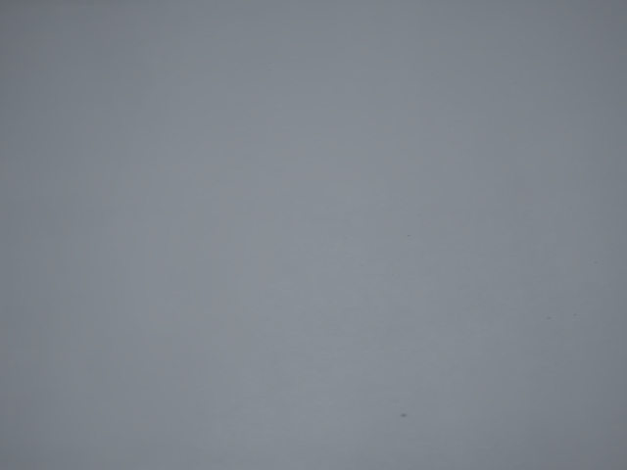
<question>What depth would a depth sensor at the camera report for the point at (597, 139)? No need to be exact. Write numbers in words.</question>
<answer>Ninety-one centimetres.</answer>
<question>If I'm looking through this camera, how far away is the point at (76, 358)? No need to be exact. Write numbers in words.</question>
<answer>Seventy-eight centimetres.</answer>
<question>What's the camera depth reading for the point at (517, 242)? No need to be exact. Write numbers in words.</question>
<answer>Eighty-three centimetres.</answer>
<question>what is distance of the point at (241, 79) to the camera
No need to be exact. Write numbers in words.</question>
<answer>Ninety-nine centimetres.</answer>
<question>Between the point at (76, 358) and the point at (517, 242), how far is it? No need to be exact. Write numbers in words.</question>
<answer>Eighteen centimetres.</answer>
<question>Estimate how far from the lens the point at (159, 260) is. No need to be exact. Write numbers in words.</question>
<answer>Eighty-four centimetres.</answer>
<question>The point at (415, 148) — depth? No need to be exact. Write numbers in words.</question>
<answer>Ninety-one centimetres.</answer>
